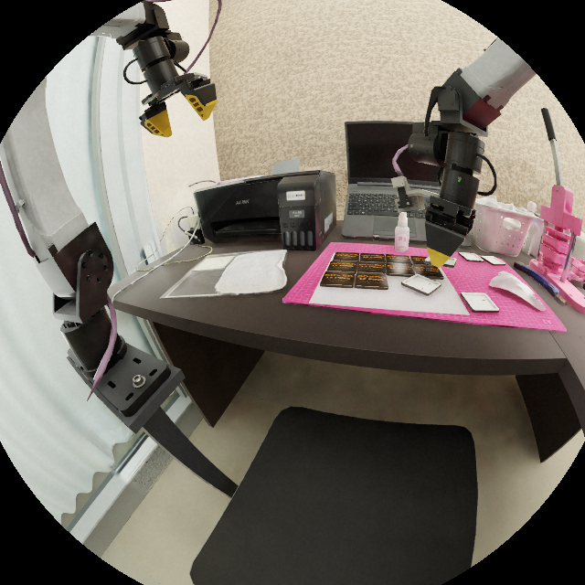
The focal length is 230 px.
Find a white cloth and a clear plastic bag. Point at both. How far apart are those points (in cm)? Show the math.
White cloth: pixel (249, 272), depth ≈ 40.8 cm
Clear plastic bag: pixel (196, 286), depth ≈ 38.9 cm
Offset across the image ≈ 10.0 cm
Depth offset = 40.8 - 38.9 = 1.9 cm
Distance = sqrt(offset across the image^2 + depth offset^2) = sqrt(10.0^2 + 1.9^2) = 10.2 cm
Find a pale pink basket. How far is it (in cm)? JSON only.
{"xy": [487, 228], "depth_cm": 39.9}
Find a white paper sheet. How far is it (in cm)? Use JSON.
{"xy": [366, 299], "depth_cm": 29.0}
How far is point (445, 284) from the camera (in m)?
0.302
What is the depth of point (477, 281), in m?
0.302
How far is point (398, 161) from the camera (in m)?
0.594
